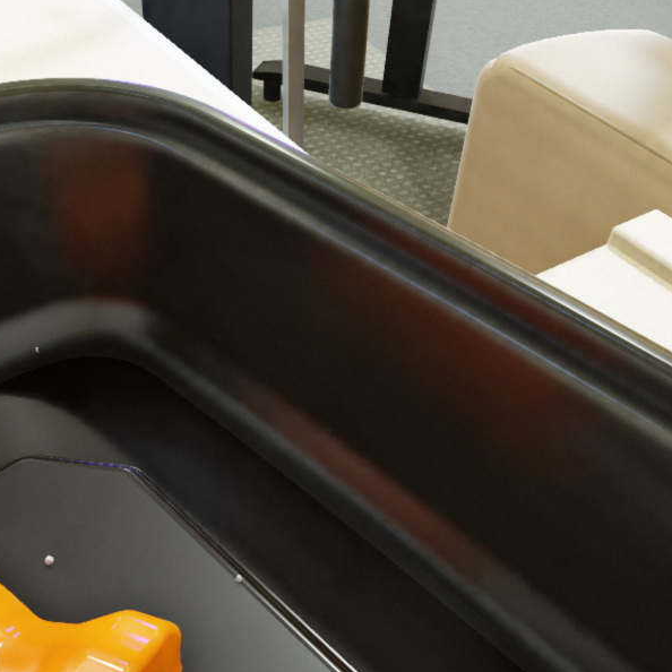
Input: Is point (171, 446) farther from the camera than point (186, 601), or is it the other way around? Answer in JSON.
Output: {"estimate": "point (171, 446)"}
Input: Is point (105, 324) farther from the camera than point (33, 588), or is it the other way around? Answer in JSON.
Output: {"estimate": "point (105, 324)"}
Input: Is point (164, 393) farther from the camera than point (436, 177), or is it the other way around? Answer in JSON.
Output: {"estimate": "point (436, 177)"}
